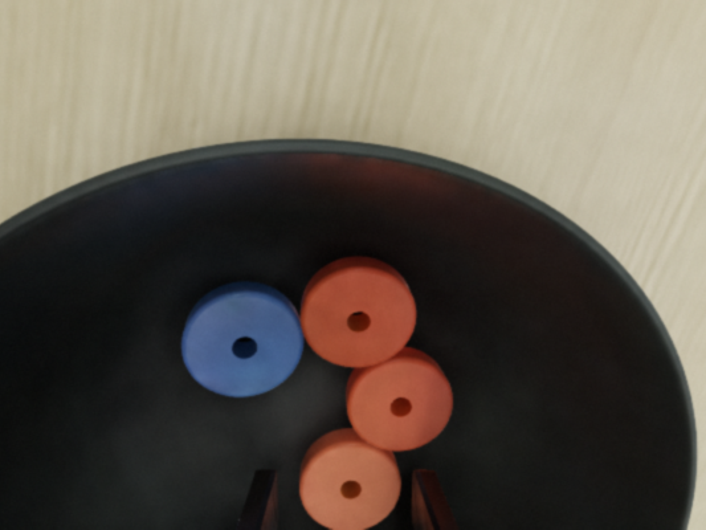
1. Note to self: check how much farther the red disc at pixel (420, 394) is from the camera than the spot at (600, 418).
~2.6 cm
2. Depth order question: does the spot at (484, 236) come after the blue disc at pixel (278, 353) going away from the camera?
No
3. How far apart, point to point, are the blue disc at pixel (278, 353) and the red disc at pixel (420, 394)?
~5.0 cm
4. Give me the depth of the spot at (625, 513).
~10.3 cm
